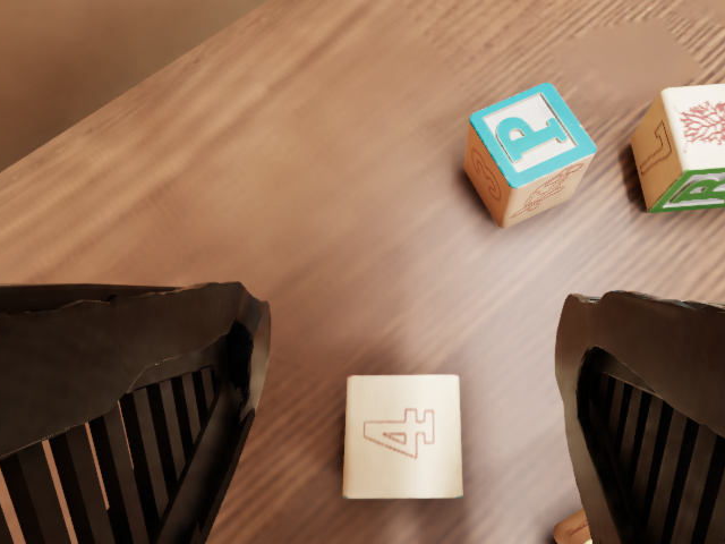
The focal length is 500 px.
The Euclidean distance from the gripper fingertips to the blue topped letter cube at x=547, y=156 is 9.2 cm.
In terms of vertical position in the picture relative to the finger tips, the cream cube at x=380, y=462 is further down.
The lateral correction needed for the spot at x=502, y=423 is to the right.
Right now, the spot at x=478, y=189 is 10.6 cm from the gripper tips.
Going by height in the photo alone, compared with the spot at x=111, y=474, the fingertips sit higher.
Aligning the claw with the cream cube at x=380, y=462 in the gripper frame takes 0.9 cm left and 4.9 cm down.
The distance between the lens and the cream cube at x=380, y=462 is 12.5 cm.
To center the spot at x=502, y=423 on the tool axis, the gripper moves 2.7 cm right and 6.0 cm down.
